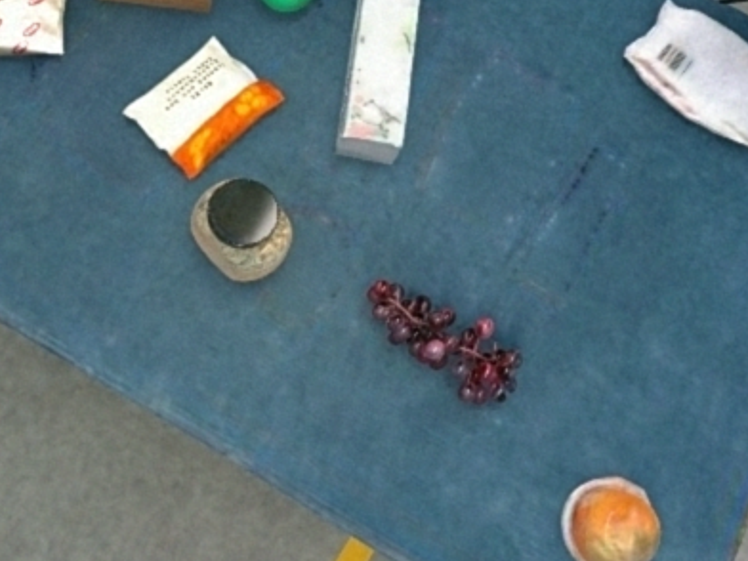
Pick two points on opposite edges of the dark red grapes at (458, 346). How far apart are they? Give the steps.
Actual size ≈ 16.8 cm
Edge pixels: (377, 280), (513, 390)
Apparent size = √((513 − 377)² + (390 − 280)²) = 175 px
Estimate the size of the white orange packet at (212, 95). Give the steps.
Actual size ≈ 12.7 cm
Edge pixels: (156, 145), (247, 66)
Apparent size = √((247 − 156)² + (145 − 66)²) = 121 px
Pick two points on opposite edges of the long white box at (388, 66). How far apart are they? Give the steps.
Actual size ≈ 6.4 cm
Edge pixels: (349, 61), (411, 70)
Apparent size = √((411 − 349)² + (70 − 61)²) = 63 px
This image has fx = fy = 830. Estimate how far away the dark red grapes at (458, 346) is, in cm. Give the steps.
Depth = focal length × actual size ÷ apparent size = 830 × 16.8 ÷ 175 = 79.7 cm
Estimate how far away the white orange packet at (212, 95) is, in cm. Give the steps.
Depth = focal length × actual size ÷ apparent size = 830 × 12.7 ÷ 121 = 87.1 cm
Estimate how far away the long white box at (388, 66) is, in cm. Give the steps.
Depth = focal length × actual size ÷ apparent size = 830 × 6.4 ÷ 63 = 84.3 cm
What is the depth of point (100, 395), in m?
1.531
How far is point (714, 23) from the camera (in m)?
0.889
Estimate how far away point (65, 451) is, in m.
1.505
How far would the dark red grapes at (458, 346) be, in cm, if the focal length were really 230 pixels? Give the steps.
Depth = focal length × actual size ÷ apparent size = 230 × 16.8 ÷ 175 = 22.1 cm
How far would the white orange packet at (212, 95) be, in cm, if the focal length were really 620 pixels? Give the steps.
Depth = focal length × actual size ÷ apparent size = 620 × 12.7 ÷ 121 = 65.1 cm
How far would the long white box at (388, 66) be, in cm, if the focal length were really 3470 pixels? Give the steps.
Depth = focal length × actual size ÷ apparent size = 3470 × 6.4 ÷ 63 = 352.5 cm
